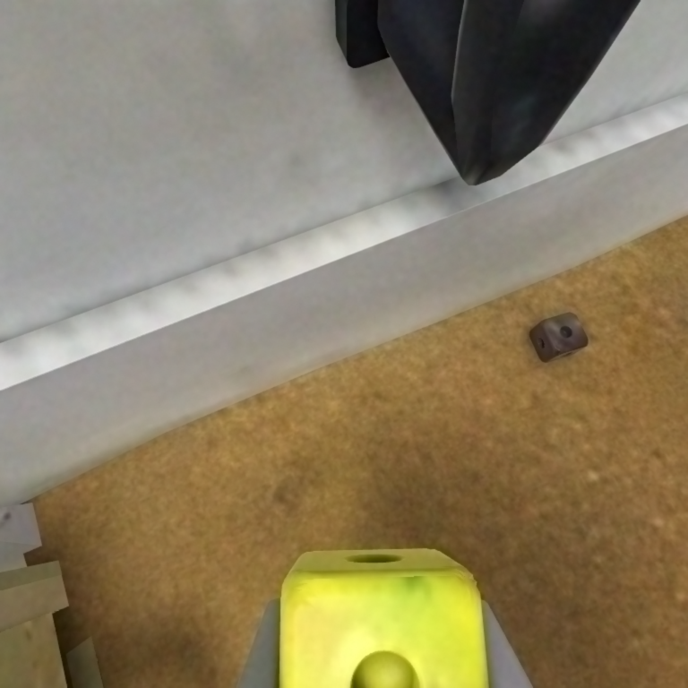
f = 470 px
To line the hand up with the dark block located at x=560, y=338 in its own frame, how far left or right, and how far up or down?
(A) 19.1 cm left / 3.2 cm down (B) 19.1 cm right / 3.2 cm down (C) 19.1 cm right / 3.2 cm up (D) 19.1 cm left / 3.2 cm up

B

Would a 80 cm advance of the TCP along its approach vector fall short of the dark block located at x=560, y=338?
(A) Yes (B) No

B

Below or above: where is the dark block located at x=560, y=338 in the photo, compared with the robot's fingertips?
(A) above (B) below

A

